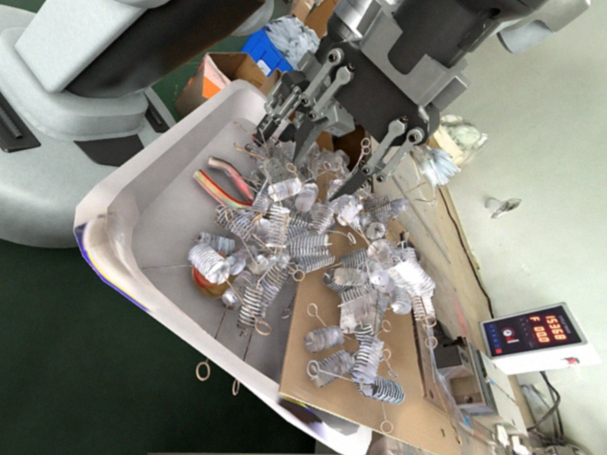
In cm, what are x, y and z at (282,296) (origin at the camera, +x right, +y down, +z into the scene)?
(-2.6, 8.3, 34.6)

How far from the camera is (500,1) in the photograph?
0.130 metres

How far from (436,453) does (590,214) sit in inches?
35.83

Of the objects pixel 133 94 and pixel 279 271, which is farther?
pixel 133 94

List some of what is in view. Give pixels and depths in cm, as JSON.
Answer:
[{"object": "counter controller", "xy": [537, 339], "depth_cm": 61.2}]

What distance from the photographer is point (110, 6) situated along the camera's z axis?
40.8cm

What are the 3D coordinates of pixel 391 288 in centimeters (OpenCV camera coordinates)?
(9.1, 6.4, 30.5)

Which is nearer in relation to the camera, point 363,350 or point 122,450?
point 363,350

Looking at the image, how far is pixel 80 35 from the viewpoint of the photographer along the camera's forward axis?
17.83 inches

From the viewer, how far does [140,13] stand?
0.408 m

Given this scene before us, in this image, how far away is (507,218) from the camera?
1.049m

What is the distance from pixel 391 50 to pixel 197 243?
0.754ft

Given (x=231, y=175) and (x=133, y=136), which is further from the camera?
(x=133, y=136)

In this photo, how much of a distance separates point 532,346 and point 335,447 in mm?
574

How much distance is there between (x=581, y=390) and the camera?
65.3 centimetres

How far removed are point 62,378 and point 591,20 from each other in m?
2.433

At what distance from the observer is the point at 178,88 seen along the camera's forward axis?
4.498 ft

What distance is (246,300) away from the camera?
25.0 cm
